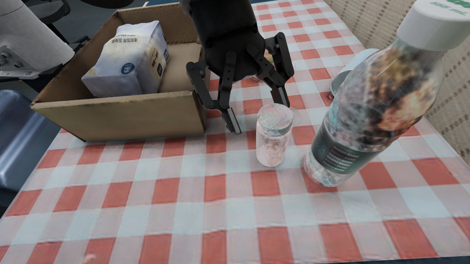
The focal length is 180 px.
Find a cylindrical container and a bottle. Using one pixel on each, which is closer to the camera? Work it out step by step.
Cylindrical container: pixel (267, 148), depth ≈ 23.7 cm
Bottle: pixel (387, 84), depth ≈ 12.0 cm
Comparison: 12.0 < 23.7
Answer: bottle
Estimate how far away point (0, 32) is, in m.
0.440
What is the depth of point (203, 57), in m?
0.332
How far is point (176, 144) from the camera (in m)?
0.329
